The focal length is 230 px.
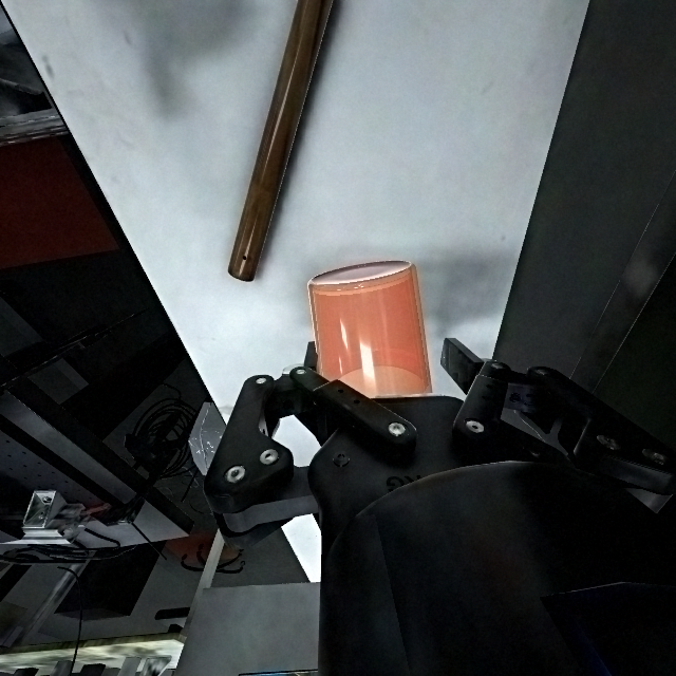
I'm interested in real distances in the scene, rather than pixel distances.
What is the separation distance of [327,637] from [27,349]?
1635 millimetres

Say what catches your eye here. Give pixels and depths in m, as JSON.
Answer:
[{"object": "wooden spoon", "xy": [269, 147], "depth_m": 0.113}]

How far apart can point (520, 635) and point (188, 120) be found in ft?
0.638

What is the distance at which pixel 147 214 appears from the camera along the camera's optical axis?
137 mm

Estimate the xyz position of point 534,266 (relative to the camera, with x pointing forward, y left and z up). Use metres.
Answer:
(0.144, -0.123, 0.044)

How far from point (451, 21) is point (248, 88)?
0.318 feet

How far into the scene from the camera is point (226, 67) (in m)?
0.108

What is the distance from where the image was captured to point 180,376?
4.179 feet

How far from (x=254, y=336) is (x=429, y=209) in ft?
0.484

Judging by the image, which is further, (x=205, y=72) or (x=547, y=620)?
(x=205, y=72)

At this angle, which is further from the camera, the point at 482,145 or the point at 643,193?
the point at 482,145

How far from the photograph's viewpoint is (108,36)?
0.337ft

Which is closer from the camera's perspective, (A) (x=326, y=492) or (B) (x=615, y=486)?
(B) (x=615, y=486)

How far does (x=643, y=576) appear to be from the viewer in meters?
0.027

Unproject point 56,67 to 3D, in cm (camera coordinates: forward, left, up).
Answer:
(10.7, 13.0, 12.5)

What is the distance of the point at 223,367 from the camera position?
191mm

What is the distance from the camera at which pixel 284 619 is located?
19.9 cm

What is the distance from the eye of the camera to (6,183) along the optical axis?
2.724 ft
